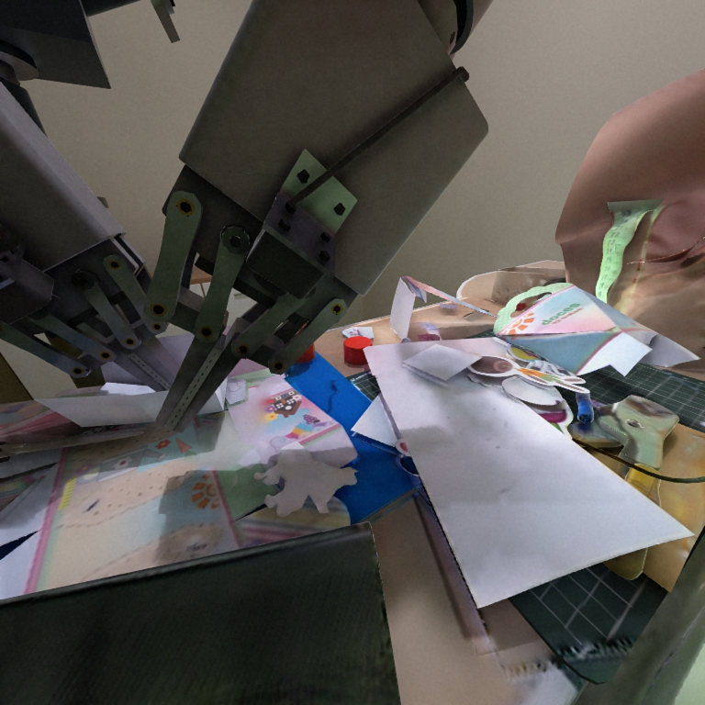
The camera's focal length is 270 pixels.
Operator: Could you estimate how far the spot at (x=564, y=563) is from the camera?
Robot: 4.3 inches
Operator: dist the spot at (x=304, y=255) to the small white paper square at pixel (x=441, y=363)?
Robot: 7.5 inches
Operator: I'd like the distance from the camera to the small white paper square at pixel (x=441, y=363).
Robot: 9.7 inches
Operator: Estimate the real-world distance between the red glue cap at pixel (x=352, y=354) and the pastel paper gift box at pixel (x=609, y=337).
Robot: 8.5 inches
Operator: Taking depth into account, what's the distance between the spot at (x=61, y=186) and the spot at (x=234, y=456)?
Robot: 7.1 inches
